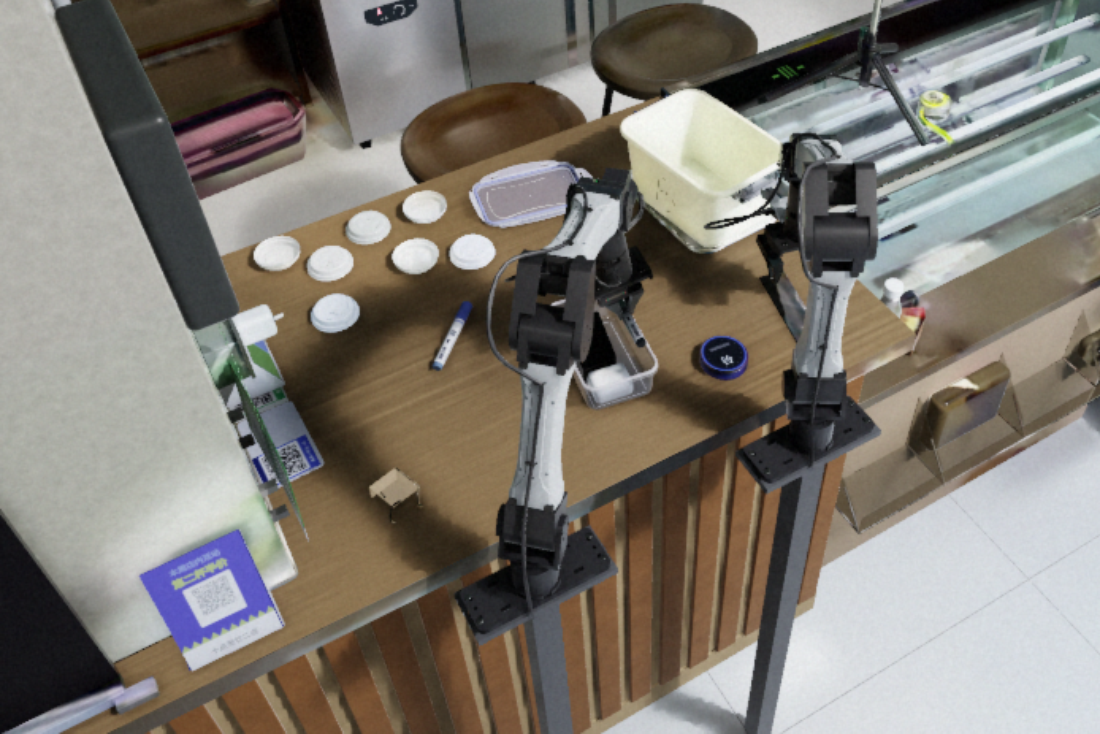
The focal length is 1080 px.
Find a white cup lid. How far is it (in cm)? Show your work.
Pixel: (327, 262)
Edges: (307, 263), (353, 263)
Span in pixels = 353 - 307 = 46 px
True span ≈ 8.0 cm
Depth = focal length · true span / span in pixels = 1080 · 8.0 / 46 = 187.8 cm
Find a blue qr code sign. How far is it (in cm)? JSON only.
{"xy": [225, 576], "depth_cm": 138.0}
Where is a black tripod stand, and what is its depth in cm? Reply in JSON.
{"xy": [867, 59], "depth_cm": 213.9}
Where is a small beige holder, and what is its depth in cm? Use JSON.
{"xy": [385, 487], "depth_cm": 157.2}
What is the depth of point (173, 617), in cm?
136.6
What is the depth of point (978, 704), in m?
2.406
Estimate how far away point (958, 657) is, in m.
2.485
